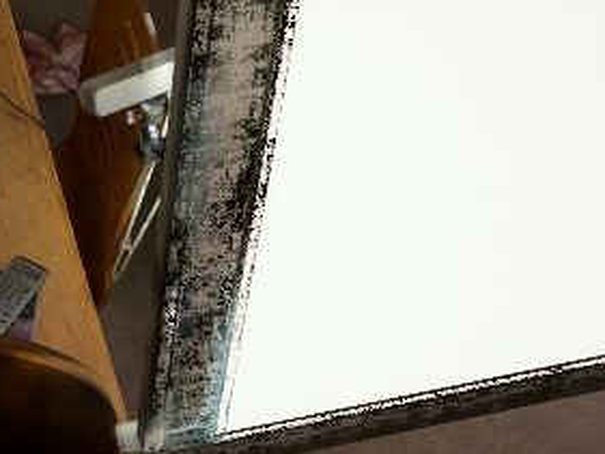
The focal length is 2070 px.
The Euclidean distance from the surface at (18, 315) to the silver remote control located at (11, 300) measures 0.02m.
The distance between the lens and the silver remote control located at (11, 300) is 2.62m.
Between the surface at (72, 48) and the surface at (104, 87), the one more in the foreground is the surface at (104, 87).
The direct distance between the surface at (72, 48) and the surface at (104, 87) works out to 1.58m.
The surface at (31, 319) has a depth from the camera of 2.62m.
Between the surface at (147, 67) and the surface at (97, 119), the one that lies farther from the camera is the surface at (97, 119).
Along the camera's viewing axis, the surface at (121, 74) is 2.35m out.
